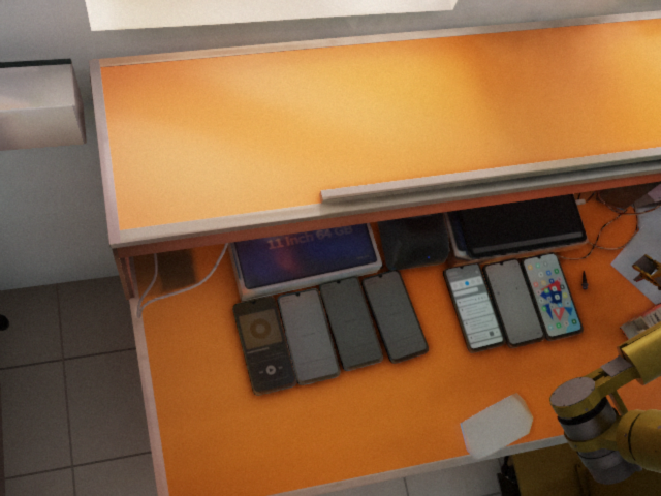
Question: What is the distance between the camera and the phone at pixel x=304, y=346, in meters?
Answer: 1.38 m

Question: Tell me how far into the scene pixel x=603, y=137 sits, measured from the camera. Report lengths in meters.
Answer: 1.28 m

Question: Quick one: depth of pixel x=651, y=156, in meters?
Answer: 1.26 m

